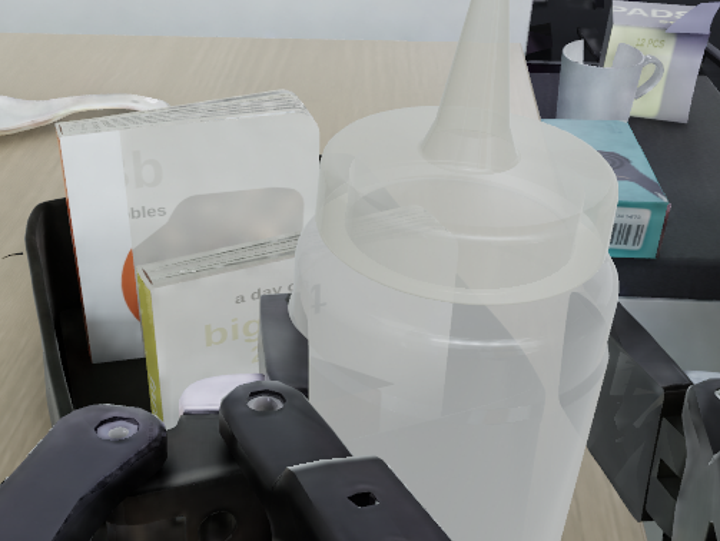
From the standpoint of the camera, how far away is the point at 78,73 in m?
0.654

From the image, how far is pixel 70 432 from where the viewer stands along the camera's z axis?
0.374 ft

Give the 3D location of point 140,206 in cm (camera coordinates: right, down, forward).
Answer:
(-7.8, -2.3, 33.9)

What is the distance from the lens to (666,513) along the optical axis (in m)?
0.138

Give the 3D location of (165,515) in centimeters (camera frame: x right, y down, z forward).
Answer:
(-2.4, 3.0, 11.6)

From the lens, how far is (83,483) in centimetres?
10.4

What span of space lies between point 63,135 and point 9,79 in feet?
1.198

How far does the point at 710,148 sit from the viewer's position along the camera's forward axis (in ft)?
3.176

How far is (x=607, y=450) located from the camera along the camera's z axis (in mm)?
156

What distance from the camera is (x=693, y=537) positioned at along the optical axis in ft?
0.378

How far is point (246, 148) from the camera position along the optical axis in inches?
13.29
